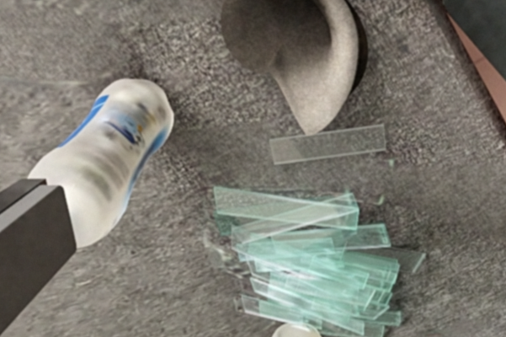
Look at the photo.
<question>The spot at (303, 56), relative to the gripper: left side or right side? Reply in plain English.</question>
<answer>To grasp the spot at (303, 56), the jaws have to slide left.</answer>
<question>Where is the white water bottle located at (130, 112) left-right relative to the gripper fingers, and how far? Reply in plain English.</question>
<answer>With respect to the gripper tips, the lateral displacement of the white water bottle located at (130, 112) is 14.8 cm to the left.</answer>
<question>Exercise: find the lateral displacement from the fingertips to the spot at (87, 120). Reply in plain English.</question>
<answer>The sideways correction needed to align the end effector with the spot at (87, 120) is 17.3 cm to the left.</answer>
<question>Which side would I find the spot at (165, 104) on relative to my fingers, left or right? Reply in plain English.</question>
<answer>Relative to my fingers, the spot at (165, 104) is on my left.</answer>
<question>By how much should the gripper move forward to bring its tips level with the white water bottle located at (130, 112)? Reply in plain English.</question>
<answer>In the pointing direction, the distance still to close between the jaws and the white water bottle located at (130, 112) is 33.6 cm.</answer>
<question>fingertips to the spot at (87, 120), forward component along the approach axis only? Reply in plain English.</question>
<answer>The axial distance from the jaws to the spot at (87, 120) is 31.6 cm.</answer>
<question>What forward advance puts the fingertips level with the spot at (303, 56)? Reply in plain English.</question>
<answer>Only counting the approach direction, the spot at (303, 56) is forward of the fingertip plane by 38.4 cm.</answer>
